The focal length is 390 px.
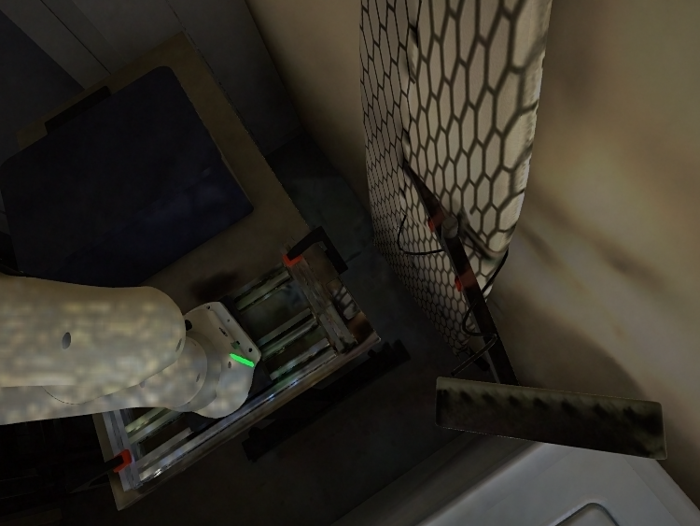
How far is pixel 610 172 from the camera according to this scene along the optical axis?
349mm

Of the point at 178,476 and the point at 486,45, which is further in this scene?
the point at 178,476

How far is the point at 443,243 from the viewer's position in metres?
0.52

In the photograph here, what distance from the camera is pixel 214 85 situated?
1.12 m

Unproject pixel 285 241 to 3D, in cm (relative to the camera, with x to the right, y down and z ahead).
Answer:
(-14.9, -5.0, 89.5)

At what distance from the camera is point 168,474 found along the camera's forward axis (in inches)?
30.04

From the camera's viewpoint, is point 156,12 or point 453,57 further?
point 156,12

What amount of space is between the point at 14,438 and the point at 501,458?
4.979 ft

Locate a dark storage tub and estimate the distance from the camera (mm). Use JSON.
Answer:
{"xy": [78, 191], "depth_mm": 777}

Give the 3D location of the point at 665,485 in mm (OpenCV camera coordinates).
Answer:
(374, 264, 459)

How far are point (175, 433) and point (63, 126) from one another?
0.70m

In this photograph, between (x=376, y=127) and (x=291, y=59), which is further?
(x=291, y=59)

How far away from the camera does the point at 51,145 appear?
0.84 metres

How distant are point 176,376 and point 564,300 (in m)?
0.57

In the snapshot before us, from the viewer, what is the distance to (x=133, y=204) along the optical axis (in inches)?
29.04

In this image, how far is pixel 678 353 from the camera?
1.354ft

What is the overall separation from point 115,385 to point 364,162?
0.96m

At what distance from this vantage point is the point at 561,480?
48.2 centimetres
